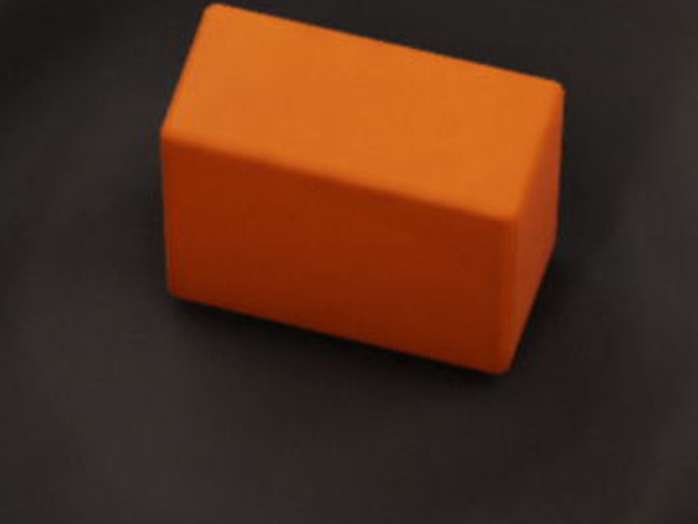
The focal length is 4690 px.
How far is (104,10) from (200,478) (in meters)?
0.061

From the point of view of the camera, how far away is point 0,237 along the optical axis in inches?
19.28

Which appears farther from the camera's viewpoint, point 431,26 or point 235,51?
point 431,26

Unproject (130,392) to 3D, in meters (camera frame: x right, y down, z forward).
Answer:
(-0.022, 0.013, 0.478)

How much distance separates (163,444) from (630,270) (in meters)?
0.053

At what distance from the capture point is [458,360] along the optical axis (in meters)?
0.477

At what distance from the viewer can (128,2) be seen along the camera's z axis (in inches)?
20.00

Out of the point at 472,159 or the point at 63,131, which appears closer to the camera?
the point at 472,159

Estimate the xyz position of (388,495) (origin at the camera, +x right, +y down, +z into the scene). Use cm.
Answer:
(0.4, 2.3, 47.1)

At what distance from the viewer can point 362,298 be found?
0.474 meters

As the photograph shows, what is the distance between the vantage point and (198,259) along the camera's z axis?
0.476 metres

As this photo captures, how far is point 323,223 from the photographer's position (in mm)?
466

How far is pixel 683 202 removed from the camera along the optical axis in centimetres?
49.3

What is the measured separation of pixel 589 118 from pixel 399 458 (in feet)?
0.159

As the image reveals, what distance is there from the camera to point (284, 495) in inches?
18.53

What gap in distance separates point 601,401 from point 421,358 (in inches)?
0.75

